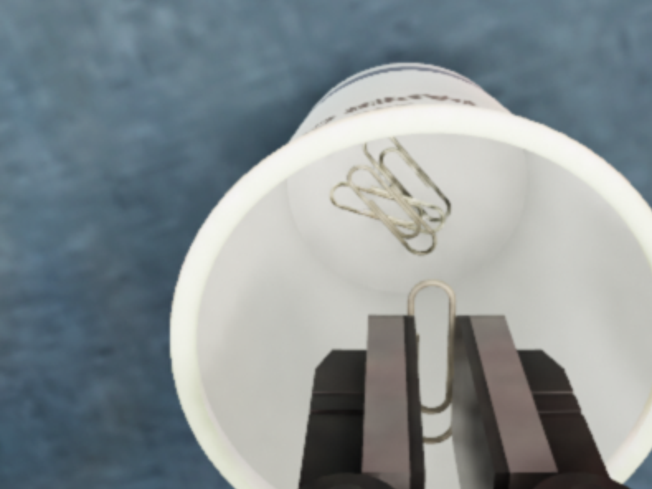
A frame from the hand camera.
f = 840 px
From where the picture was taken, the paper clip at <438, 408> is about 12.9 cm away.
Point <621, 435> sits 13.5 cm from the camera.
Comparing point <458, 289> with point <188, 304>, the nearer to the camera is point <188, 304>.
